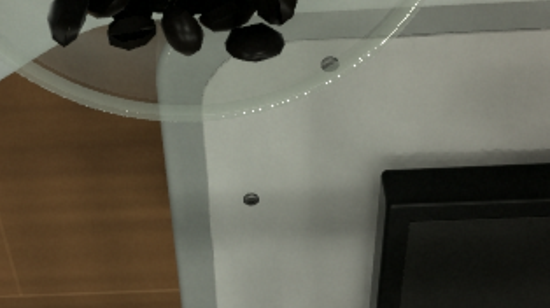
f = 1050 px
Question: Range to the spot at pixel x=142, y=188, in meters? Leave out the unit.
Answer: 1.373

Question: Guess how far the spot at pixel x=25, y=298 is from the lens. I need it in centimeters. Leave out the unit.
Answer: 151.8

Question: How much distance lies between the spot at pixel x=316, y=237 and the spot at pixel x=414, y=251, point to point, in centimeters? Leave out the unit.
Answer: 7.1

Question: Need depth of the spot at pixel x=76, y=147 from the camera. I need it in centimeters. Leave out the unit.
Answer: 131.7

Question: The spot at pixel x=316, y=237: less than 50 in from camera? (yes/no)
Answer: yes

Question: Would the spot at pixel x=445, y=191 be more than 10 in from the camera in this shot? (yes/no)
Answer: yes

